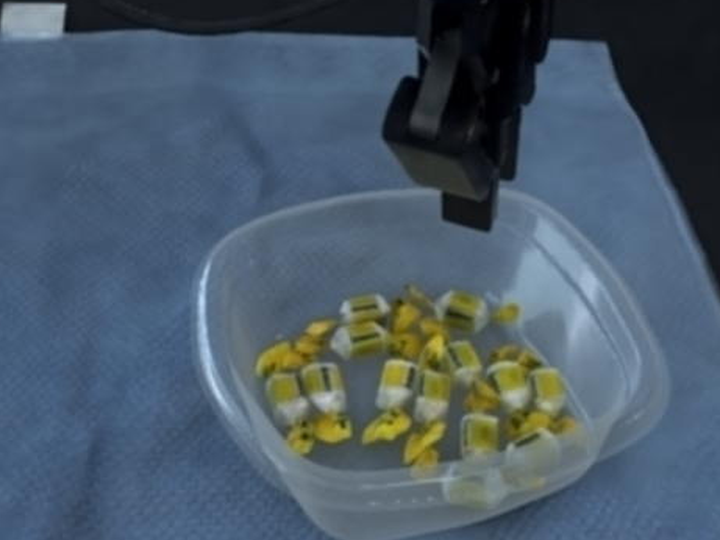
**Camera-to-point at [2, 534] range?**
About 413 millimetres.

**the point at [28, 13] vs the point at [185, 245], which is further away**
The point at [28, 13].

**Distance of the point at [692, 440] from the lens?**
About 454 millimetres.

